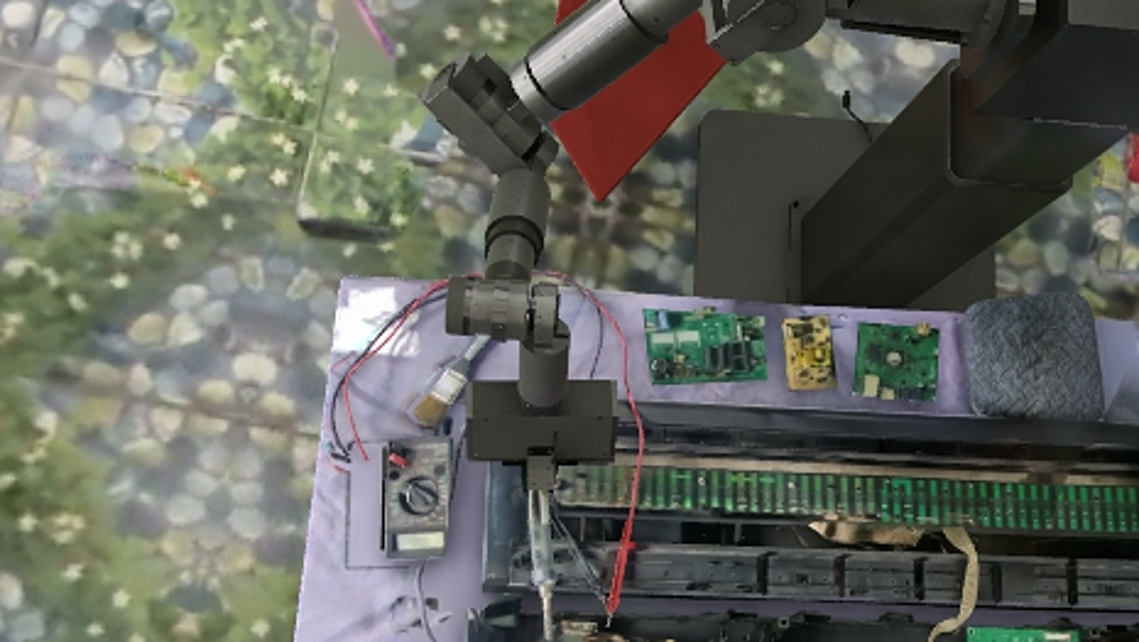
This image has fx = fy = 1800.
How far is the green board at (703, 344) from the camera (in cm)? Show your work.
Physical size ≈ 13.9 cm
Edges: (646, 347), (763, 342)
Size in the image = √((763 − 646)² + (347 − 342)²) = 117 px
Distance from the camera = focal length × physical size ÷ size in the image = 1800 × 13.9 ÷ 117 = 213.8 cm
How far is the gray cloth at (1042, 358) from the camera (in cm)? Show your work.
Physical size ≈ 16.3 cm
Edges: (965, 365), (1099, 354)
Size in the image = √((1099 − 965)² + (365 − 354)²) = 134 px
Distance from the camera = focal length × physical size ÷ size in the image = 1800 × 16.3 ÷ 134 = 219.0 cm
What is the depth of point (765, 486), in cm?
201.3
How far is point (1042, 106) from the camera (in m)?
1.838
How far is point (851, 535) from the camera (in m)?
2.032
